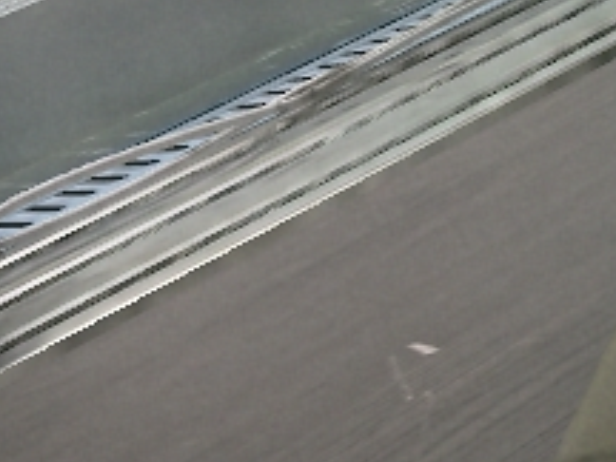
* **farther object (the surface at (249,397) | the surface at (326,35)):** The surface at (326,35).
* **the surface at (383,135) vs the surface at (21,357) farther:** The surface at (383,135).
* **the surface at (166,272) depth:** 44.6 cm.
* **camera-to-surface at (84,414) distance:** 37.1 cm.
